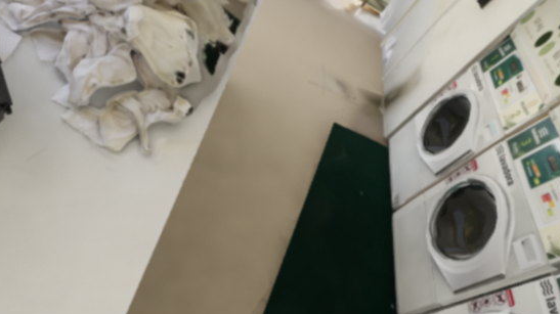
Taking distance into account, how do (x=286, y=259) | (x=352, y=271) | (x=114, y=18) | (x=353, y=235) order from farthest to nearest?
(x=353, y=235) → (x=352, y=271) → (x=286, y=259) → (x=114, y=18)

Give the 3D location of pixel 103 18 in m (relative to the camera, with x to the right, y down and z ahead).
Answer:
(-0.404, -0.317, 0.841)

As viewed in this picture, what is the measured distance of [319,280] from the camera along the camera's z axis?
1928mm

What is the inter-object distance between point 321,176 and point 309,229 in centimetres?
41.8

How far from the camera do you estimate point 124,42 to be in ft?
2.771

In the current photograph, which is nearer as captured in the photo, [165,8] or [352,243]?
[165,8]

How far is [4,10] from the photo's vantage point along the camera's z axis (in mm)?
893

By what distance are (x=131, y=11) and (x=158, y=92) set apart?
0.653ft

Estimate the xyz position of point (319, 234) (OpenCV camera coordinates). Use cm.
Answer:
(22.6, 44.2, 210.0)

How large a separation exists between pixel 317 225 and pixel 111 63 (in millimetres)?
1553

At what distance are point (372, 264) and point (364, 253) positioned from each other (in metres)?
0.073

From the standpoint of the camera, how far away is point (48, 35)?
912 millimetres

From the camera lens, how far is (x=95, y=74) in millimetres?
815

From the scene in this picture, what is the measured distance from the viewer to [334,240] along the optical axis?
212.3 cm

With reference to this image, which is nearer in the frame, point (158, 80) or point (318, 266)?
point (158, 80)

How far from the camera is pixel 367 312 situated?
1.951 meters

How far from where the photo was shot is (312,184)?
229.7cm
